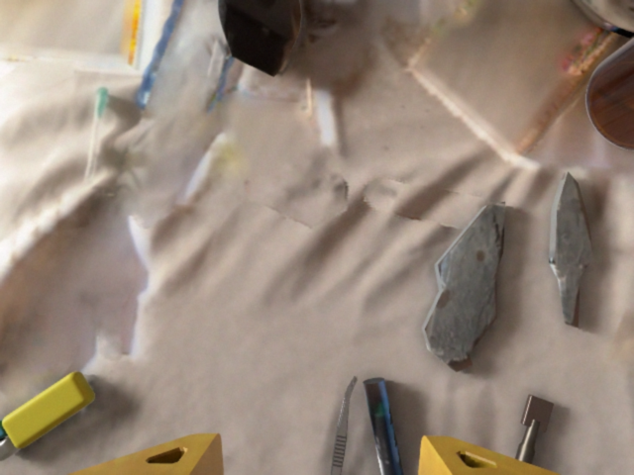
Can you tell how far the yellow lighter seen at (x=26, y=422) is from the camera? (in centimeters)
25 centimeters
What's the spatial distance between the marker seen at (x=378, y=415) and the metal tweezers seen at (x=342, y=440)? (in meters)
0.03 meters
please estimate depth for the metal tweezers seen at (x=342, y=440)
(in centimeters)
26 centimeters
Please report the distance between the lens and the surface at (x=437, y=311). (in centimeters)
27 centimeters
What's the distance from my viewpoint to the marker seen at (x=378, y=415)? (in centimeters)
25 centimeters
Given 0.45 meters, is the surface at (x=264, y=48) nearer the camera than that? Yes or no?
yes
